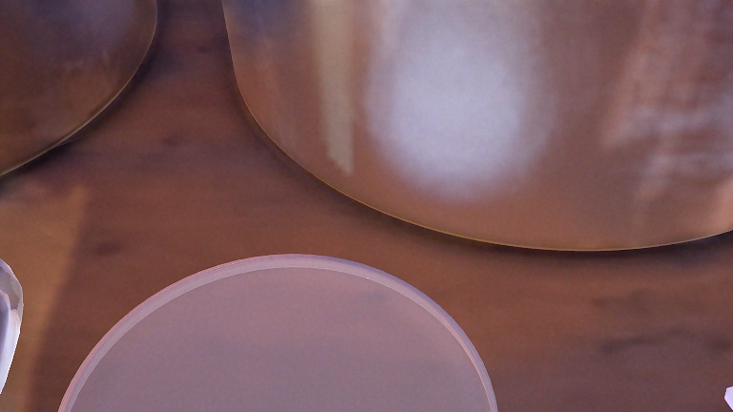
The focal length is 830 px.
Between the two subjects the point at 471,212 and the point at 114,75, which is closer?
the point at 471,212

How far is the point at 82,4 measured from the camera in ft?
1.172

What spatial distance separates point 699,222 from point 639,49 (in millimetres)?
89

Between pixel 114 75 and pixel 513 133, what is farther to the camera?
pixel 114 75

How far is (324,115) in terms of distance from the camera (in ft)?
1.058

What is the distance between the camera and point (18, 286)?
0.249 m

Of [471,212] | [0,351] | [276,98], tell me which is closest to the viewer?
[0,351]

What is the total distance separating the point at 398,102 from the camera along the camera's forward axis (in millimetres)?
293

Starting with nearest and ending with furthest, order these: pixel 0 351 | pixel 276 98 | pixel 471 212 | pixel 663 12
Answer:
1. pixel 0 351
2. pixel 663 12
3. pixel 471 212
4. pixel 276 98

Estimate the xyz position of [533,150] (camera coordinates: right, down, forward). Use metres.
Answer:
(0.058, -0.019, 0.286)

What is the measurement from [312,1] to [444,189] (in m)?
0.084

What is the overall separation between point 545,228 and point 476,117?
5.6cm

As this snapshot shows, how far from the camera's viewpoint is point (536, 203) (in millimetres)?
303

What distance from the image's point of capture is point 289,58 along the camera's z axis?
1.046ft

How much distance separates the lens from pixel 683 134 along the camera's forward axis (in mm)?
279

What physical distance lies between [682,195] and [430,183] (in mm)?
91

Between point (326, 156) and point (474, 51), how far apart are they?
93 mm

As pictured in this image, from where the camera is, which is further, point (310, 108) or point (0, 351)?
point (310, 108)

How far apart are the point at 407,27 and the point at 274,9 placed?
6.3 centimetres

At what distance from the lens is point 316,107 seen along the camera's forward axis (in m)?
0.323

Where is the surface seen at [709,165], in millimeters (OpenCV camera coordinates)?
(121, -14, 291)

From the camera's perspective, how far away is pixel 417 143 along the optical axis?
30.2 centimetres

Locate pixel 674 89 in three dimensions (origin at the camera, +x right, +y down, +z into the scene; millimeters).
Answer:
(99, -37, 265)
